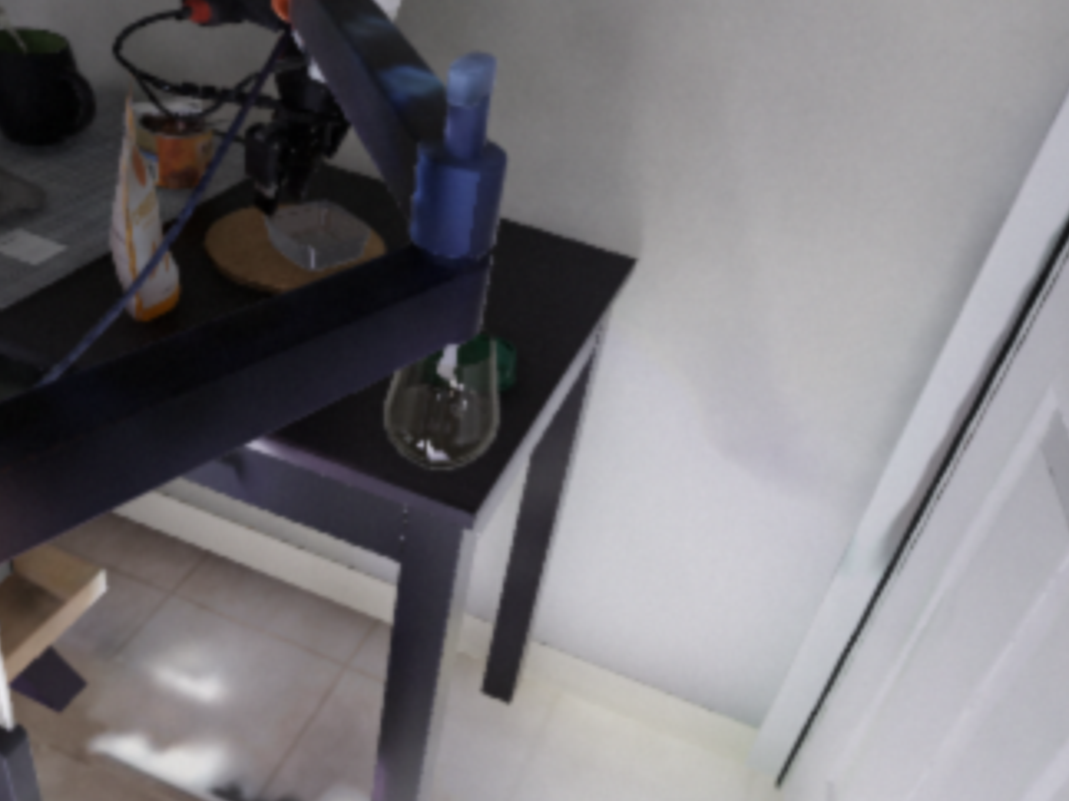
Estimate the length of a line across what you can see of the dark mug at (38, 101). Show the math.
Physical size ≈ 13.5 cm
Edge pixels: (38, 30), (38, 144)
Size in the image = 144 − 30 = 114 px
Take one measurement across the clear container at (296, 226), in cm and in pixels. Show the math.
Physical size ≈ 9.4 cm
Edge pixels: (274, 246), (362, 221)
Size in the image = √((362 − 274)² + (246 − 221)²) = 91 px
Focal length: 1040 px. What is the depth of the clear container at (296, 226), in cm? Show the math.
Distance = focal length × physical size / size in the image = 1040 × 9.4 / 91 = 107.4 cm
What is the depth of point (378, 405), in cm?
88.5
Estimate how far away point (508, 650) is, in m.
1.513
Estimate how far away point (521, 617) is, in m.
1.466
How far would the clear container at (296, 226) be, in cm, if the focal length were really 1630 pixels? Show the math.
Distance = focal length × physical size / size in the image = 1630 × 9.4 / 91 = 168.4 cm
